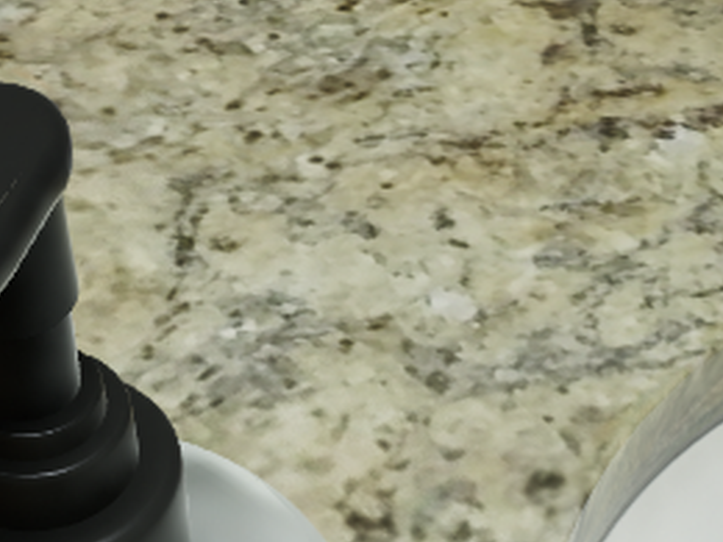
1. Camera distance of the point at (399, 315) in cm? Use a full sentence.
By my estimate, the point at (399, 315) is 41 centimeters from the camera.
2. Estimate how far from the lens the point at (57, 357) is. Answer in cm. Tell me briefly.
The point at (57, 357) sits 16 centimeters from the camera.
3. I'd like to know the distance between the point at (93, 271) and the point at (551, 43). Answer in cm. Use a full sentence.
A string stretched from the point at (93, 271) to the point at (551, 43) would measure 15 centimeters.
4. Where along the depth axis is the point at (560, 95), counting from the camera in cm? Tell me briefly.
The point at (560, 95) sits 48 centimeters from the camera.
